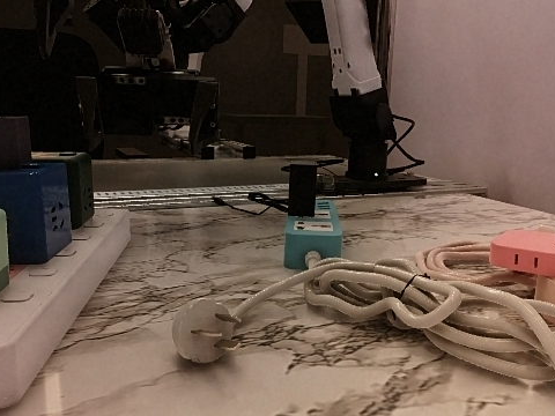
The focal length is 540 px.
the light blue power strip at x=312, y=232 distance to camera (centimeters) ... 45.1
the small dark grey plug at x=5, y=151 depth from viewpoint (centimeters) ... 34.6
the black plug at x=305, y=172 camera distance (centimeters) ... 49.9
the pink flat plug adapter at x=528, y=245 distance to camera (centimeters) ... 37.8
